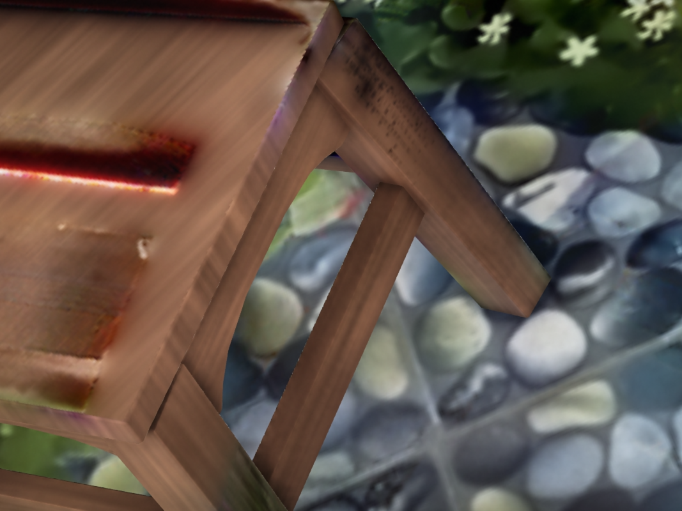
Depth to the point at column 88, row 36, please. 43.1 inches
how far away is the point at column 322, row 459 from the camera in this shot 48.0 inches
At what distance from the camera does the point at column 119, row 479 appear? 49.9 inches
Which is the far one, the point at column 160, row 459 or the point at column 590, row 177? the point at column 590, row 177
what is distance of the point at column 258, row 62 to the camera 41.0 inches
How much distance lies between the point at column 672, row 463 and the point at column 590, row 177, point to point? 7.7 inches
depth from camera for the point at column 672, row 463 44.7 inches
